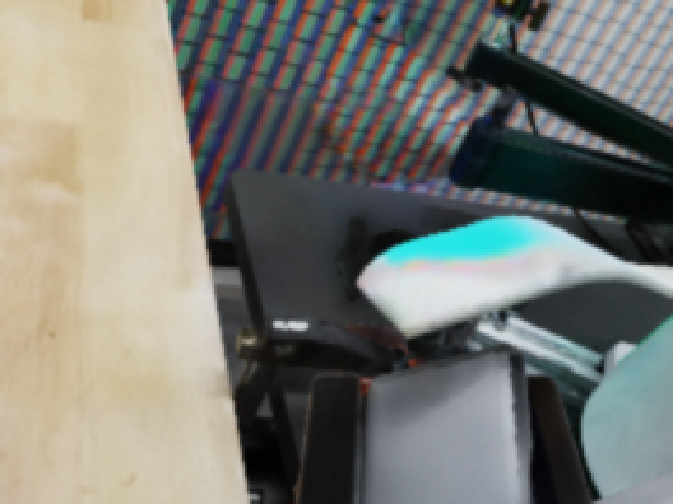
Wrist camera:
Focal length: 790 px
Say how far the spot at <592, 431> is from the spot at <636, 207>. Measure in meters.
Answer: 0.251 meters
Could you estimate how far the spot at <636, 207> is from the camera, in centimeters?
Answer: 61.4 centimeters
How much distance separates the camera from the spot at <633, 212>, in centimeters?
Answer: 61.8 centimeters
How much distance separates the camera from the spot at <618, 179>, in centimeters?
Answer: 58.7 centimeters
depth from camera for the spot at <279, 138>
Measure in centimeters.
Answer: 125.3 centimeters
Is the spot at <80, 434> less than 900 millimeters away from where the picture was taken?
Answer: yes
